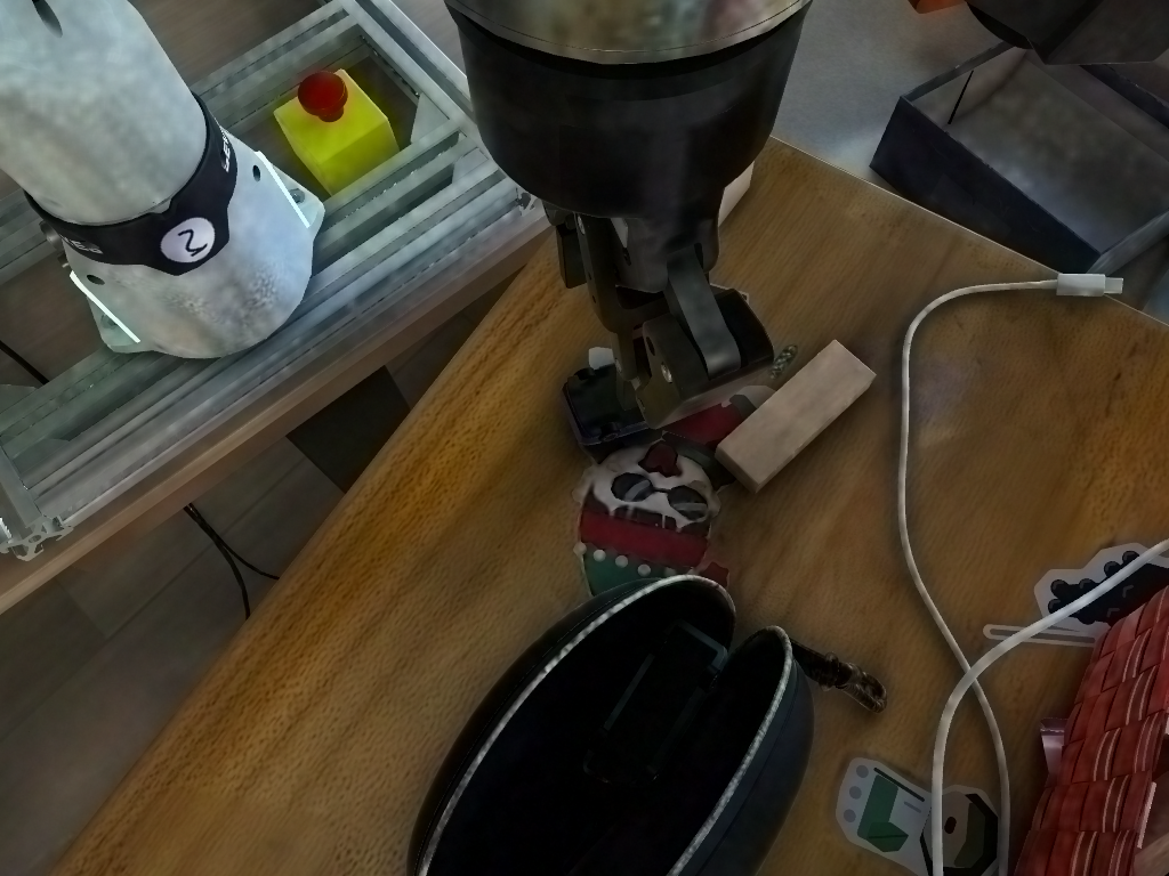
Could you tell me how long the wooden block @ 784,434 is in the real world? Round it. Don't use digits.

eight centimetres

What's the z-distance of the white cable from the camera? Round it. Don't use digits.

thirty-nine centimetres

